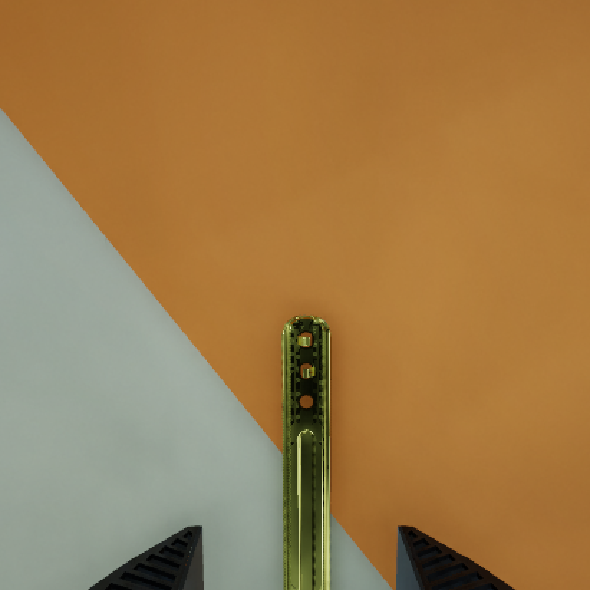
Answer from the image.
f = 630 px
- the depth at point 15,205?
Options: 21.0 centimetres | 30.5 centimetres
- 21.0 centimetres
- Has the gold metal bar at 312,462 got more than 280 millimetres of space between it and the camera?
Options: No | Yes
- No
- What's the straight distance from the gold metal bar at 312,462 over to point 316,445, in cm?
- 0.6 centimetres
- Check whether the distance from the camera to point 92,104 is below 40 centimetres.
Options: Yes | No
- Yes
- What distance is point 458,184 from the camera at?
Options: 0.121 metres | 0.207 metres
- 0.207 metres
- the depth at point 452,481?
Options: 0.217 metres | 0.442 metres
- 0.217 metres
